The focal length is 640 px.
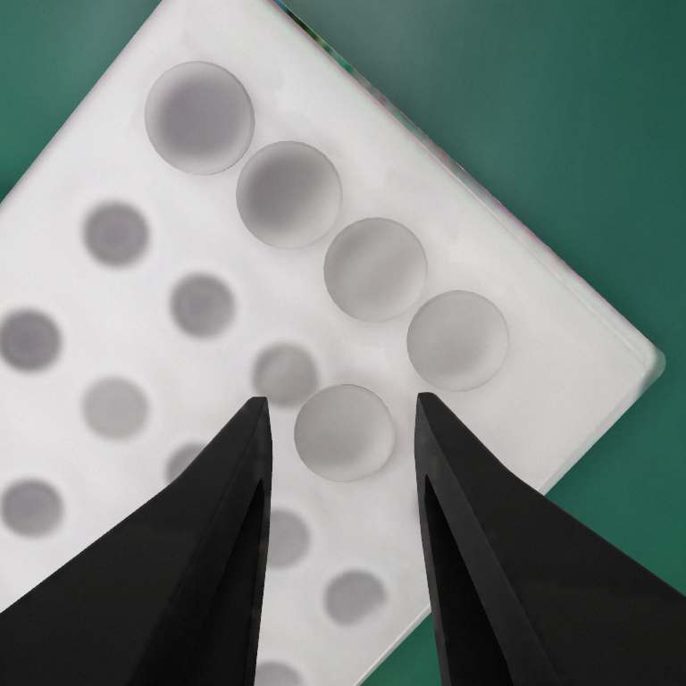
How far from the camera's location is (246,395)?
4.96 inches

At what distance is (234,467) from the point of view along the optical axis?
0.278 feet

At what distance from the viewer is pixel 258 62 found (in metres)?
0.12

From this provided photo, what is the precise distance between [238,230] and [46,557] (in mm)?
78

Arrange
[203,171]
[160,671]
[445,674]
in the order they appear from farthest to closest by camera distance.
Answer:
[203,171]
[445,674]
[160,671]

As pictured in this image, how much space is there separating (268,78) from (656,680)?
0.11 m

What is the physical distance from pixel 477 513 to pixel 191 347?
7.1 centimetres

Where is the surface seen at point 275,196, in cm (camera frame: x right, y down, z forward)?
(-1.2, -2.7, 11.8)

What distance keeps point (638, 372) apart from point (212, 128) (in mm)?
95

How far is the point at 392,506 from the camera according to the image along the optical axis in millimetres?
130

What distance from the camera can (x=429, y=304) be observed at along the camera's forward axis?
0.400 feet

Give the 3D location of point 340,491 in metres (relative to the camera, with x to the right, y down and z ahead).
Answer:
(0.000, 0.030, 0.130)

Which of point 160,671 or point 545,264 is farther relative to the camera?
point 545,264

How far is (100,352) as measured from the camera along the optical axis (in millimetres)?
124

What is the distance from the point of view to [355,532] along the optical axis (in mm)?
131

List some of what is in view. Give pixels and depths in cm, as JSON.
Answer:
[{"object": "round grey disc", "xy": [326, 426], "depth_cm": 12.5}]

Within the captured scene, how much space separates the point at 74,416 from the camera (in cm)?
12.6

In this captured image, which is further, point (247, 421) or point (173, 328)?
point (173, 328)
